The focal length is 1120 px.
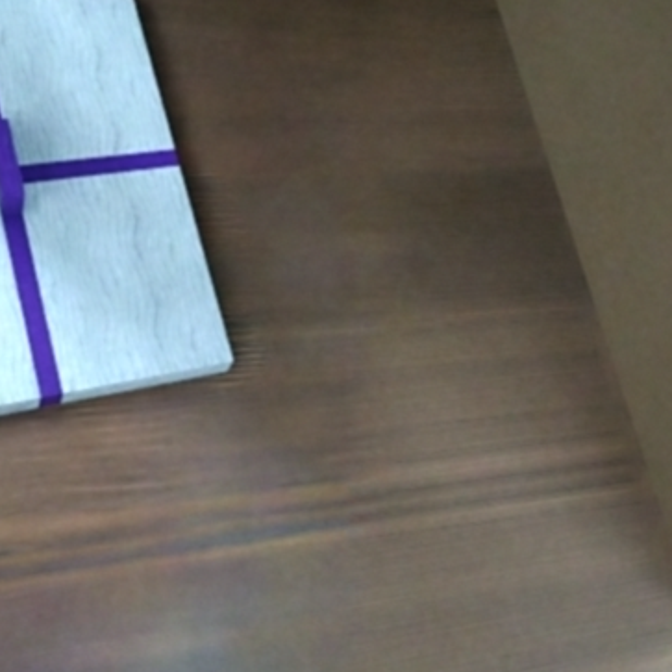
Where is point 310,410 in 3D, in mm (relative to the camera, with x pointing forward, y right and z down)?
(759, -17, 50)

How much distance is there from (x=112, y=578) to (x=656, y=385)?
15.61 inches

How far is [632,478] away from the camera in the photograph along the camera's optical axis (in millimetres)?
814

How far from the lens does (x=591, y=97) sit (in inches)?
32.79

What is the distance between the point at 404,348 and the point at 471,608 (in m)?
0.18

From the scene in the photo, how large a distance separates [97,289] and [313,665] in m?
0.27

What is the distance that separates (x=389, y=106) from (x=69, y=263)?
0.29m

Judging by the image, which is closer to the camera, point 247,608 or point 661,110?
point 247,608

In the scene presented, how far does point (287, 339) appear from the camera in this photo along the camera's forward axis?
77.4cm

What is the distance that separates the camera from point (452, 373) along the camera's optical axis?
80.2 cm

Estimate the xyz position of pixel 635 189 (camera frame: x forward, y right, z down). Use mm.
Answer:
(795, 215, -105)

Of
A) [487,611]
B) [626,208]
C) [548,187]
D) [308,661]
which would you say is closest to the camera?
[308,661]

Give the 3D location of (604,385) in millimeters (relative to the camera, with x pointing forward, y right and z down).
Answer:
(836, 200, 37)

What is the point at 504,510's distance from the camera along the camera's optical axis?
30.50 inches

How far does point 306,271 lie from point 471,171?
16.9 centimetres

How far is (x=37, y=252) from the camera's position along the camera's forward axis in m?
0.72

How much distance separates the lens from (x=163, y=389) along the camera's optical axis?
2.410 feet

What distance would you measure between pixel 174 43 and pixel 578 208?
33.3 cm

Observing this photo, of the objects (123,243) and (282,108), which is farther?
(282,108)

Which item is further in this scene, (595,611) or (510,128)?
(510,128)

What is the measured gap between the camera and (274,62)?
33.68 inches

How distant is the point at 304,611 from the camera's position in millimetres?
709

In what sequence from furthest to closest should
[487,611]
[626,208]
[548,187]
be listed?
[548,187] > [626,208] > [487,611]
